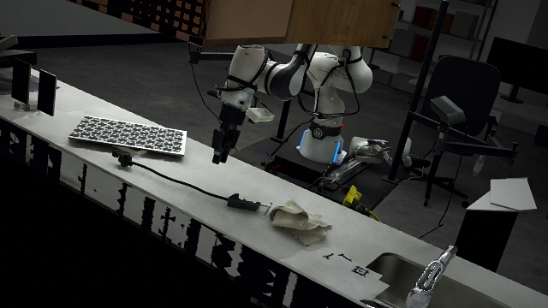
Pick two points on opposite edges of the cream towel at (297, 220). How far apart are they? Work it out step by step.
Actual span ≈ 15.9 cm
Opposite edges: (274, 207), (323, 236)
Span in the image = sqrt((323 - 274)^2 + (236 - 207)^2) = 57 px
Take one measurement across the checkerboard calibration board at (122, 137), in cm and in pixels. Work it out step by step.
Actual span ≈ 37.0 cm
Opposite edges: (74, 129), (184, 147)
Span in the image = sqrt((184 - 74)^2 + (147 - 129)^2) = 111 px
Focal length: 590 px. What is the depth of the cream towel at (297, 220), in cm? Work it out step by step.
Distance = focal length * actual span / span in the image = 590 * 15.9 / 57 = 164.6 cm
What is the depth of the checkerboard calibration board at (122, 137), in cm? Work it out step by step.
Distance = focal length * actual span / span in the image = 590 * 37.0 / 111 = 196.7 cm
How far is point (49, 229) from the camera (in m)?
2.006
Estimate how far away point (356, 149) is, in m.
2.422
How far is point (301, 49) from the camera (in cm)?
171.5
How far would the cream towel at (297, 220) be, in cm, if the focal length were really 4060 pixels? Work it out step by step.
Distance = focal length * actual span / span in the image = 4060 * 15.9 / 57 = 1132.5 cm
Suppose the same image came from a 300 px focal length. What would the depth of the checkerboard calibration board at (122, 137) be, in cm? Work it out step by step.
Distance = focal length * actual span / span in the image = 300 * 37.0 / 111 = 100.0 cm
